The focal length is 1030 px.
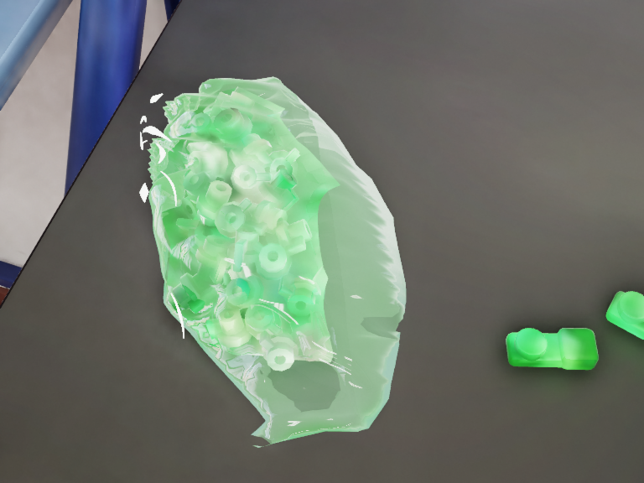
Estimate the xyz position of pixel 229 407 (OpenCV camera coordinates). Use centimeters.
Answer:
(-3.5, 6.2, 38.8)

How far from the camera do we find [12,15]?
495 mm

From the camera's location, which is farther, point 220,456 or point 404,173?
point 404,173

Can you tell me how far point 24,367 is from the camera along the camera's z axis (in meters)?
0.396

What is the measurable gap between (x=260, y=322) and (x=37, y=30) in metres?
0.212

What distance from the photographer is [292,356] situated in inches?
15.21

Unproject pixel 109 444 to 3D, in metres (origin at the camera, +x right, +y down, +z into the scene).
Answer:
(-0.078, 0.075, 0.380)

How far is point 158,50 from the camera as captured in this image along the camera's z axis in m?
0.481

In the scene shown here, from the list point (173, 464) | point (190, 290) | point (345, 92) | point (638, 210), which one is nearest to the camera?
point (173, 464)

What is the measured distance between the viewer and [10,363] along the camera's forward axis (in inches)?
15.62

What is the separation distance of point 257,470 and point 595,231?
0.173 metres

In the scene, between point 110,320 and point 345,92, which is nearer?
point 110,320

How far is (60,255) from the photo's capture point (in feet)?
1.386

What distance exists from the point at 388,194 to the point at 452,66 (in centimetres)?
7.9

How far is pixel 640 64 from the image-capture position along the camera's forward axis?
48.0 centimetres

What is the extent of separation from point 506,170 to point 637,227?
0.196 feet

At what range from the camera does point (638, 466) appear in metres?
0.377

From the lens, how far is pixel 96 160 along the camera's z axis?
0.448m

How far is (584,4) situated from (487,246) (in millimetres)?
149

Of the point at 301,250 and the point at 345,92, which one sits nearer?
the point at 301,250

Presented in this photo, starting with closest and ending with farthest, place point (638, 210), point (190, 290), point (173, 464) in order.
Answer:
point (173, 464) < point (190, 290) < point (638, 210)

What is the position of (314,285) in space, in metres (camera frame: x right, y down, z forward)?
(-0.003, 0.017, 0.391)
